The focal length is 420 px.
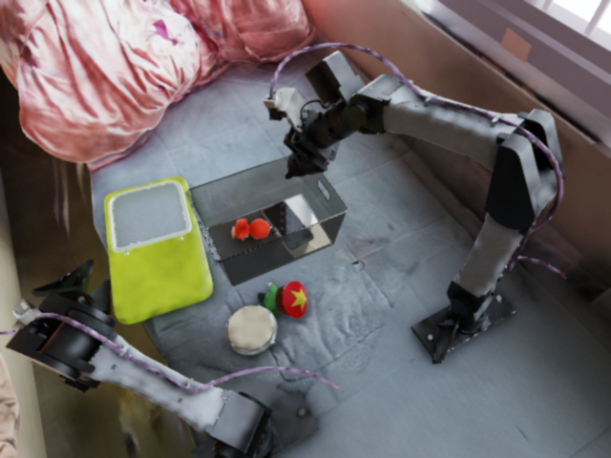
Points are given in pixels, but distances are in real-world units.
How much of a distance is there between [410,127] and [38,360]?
0.600 metres

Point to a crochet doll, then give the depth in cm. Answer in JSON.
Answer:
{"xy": [282, 303], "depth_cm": 84.6}

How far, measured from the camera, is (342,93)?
2.158 ft

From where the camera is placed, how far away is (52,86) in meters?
0.983

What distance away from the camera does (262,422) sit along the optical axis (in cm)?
66.9

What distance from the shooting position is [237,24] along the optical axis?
1.203m

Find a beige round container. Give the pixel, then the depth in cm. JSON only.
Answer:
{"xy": [253, 322], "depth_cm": 82.9}

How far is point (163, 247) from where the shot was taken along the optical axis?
948 mm

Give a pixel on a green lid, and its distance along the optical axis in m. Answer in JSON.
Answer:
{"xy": [149, 258], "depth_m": 0.932}

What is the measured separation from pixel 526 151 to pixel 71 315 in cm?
63.7

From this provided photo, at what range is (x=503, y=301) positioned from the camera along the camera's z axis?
2.830ft

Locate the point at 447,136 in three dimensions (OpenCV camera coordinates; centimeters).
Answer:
(19.2, -12.5, 56.6)

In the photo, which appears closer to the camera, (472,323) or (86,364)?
(86,364)

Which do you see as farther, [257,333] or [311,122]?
[257,333]

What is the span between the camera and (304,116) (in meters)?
0.764

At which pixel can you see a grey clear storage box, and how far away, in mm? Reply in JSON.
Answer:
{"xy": [225, 204], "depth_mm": 981}

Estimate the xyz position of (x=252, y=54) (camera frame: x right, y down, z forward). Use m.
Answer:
(-0.166, -0.545, 1.308)

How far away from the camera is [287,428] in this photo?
28.66 inches

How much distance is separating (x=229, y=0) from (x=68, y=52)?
0.431 meters

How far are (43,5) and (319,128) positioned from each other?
780mm

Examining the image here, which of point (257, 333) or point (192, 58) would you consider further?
point (192, 58)

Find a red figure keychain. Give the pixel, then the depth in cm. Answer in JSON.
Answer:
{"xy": [262, 231], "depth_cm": 95.4}
